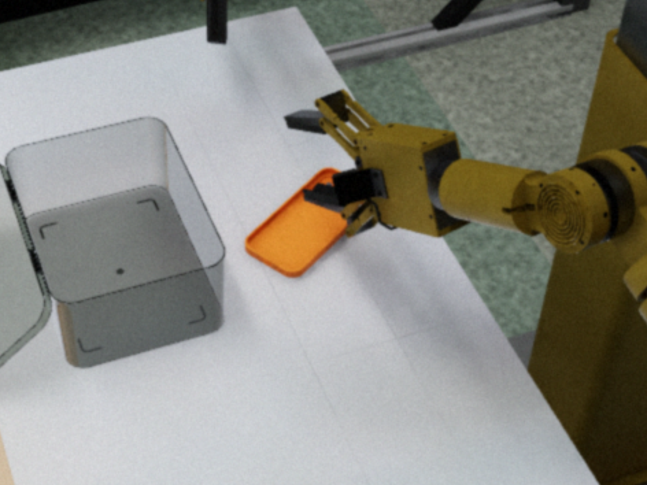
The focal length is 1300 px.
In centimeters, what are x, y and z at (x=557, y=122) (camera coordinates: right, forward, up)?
(44.7, 249.8, 22.9)

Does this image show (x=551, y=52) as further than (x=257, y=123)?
Yes

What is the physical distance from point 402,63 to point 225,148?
46.61 inches

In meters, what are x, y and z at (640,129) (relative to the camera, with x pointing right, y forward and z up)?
(0.345, 1.421, 0.123)

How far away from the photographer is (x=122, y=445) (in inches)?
47.10

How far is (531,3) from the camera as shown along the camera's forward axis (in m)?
2.712

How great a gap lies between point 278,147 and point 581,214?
594 millimetres

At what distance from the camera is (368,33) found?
2.675 metres

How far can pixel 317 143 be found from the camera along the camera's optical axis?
1495 millimetres

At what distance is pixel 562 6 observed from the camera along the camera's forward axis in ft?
8.894

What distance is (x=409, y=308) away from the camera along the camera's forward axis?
1.324 metres

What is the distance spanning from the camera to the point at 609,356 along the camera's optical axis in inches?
64.46

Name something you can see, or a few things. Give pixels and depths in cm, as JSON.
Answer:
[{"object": "transparent grey box", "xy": [121, 296], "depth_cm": 120.3}]

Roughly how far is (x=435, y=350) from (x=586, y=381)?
47.8cm

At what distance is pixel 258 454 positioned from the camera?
119.5cm

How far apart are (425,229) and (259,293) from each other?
0.891 ft

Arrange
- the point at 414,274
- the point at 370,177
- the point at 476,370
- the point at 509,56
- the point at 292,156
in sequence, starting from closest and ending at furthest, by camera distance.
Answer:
the point at 370,177 < the point at 476,370 < the point at 414,274 < the point at 292,156 < the point at 509,56

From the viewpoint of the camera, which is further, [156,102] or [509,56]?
[509,56]
